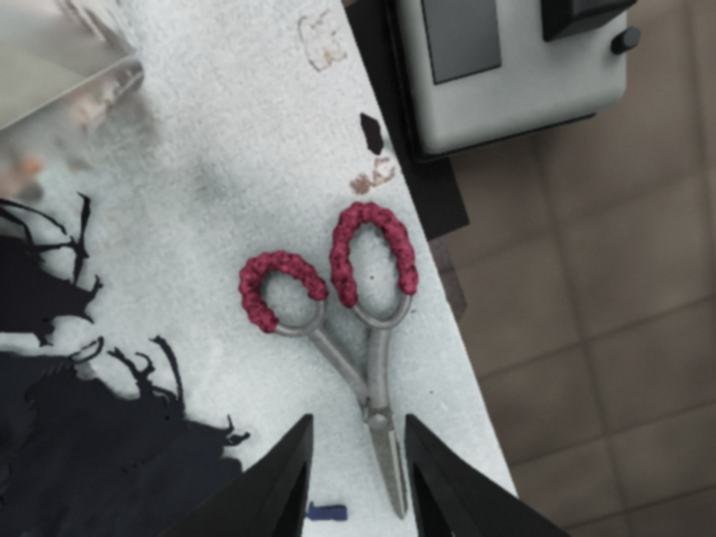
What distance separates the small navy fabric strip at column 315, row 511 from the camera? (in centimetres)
18.6
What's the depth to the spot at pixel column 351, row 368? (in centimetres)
15.1
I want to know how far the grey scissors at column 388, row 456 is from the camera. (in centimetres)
16.7
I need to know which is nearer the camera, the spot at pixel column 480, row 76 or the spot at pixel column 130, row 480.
spot at pixel column 130, row 480
